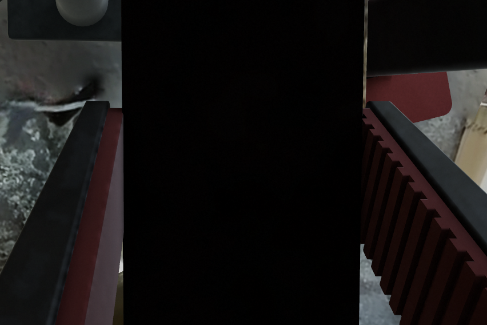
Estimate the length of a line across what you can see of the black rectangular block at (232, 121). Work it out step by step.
Actual size ≈ 4.5 cm
Opposite edges: (123, 121), (362, 121)
Apparent size = 362 - 123 = 239 px
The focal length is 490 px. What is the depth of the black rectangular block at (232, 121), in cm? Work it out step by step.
Depth = focal length · actual size / apparent size = 490 · 4.5 / 239 = 9.2 cm
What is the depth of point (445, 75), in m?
1.259
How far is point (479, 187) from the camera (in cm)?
7.1
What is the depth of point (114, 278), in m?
0.079
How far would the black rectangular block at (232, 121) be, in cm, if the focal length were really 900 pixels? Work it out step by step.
Depth = focal length · actual size / apparent size = 900 · 4.5 / 239 = 16.9 cm
